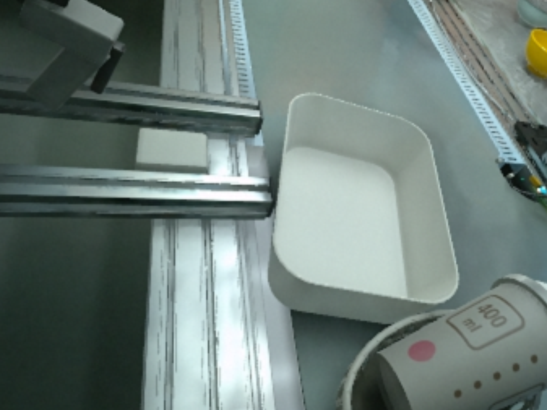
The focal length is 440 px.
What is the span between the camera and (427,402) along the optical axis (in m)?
0.259

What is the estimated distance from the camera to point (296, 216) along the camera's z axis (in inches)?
17.11

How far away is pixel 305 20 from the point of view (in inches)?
26.44

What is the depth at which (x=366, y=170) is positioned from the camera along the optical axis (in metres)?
0.496

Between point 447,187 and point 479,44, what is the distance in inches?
17.85

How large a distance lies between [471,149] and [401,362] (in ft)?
1.321

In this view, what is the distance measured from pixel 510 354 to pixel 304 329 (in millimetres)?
162

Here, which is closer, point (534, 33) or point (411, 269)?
point (411, 269)

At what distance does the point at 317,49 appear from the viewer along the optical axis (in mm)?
629

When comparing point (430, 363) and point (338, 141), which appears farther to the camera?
point (338, 141)

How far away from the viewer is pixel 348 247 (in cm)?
42.7

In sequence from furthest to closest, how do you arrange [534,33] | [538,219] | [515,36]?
[515,36], [534,33], [538,219]

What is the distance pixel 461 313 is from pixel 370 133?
241 mm

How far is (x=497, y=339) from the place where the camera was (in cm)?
26.9

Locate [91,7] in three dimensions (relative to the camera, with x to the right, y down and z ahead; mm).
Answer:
(-124, -140, 317)

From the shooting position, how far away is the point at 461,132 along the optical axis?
0.596m

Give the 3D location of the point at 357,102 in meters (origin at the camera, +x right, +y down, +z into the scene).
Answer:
(0.117, -0.140, 0.575)
